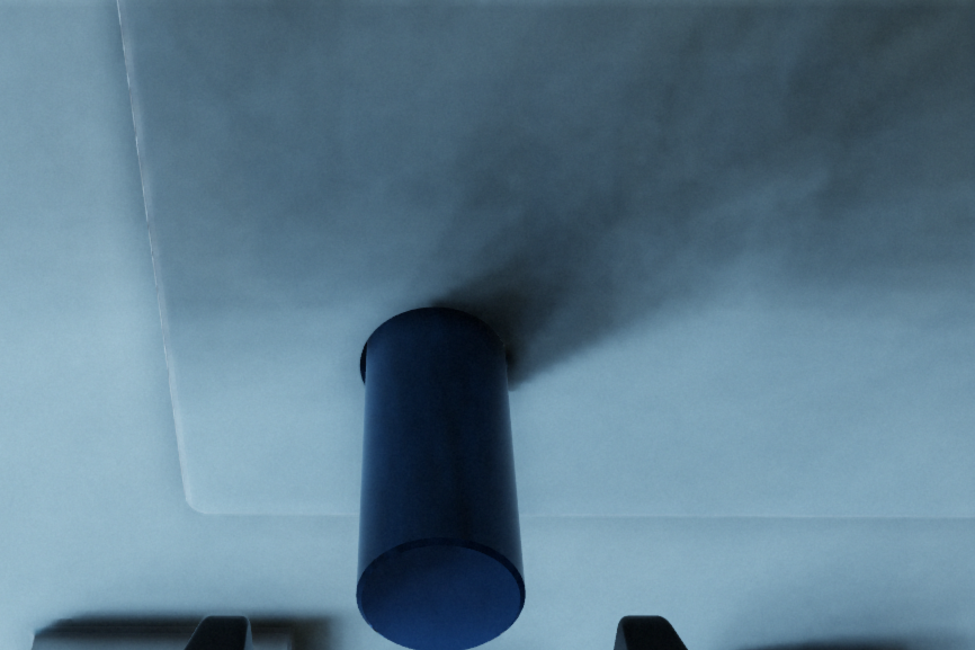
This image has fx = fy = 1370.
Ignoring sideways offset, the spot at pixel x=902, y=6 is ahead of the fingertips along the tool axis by 4 cm.
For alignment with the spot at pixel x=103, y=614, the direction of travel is left.
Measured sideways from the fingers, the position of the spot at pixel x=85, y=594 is 5 cm left.
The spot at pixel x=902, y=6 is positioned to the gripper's right.
